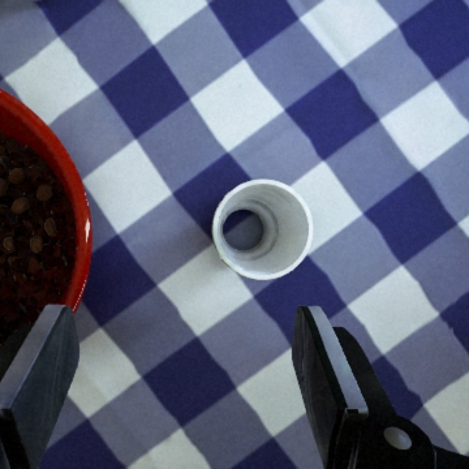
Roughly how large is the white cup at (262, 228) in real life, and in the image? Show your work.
True size ≈ 4.4 cm
Opposite edges: (262, 179), (262, 280)
Apparent size = 280 - 179 = 101 px
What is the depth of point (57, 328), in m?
0.097
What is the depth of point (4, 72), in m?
0.231
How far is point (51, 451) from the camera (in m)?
0.234
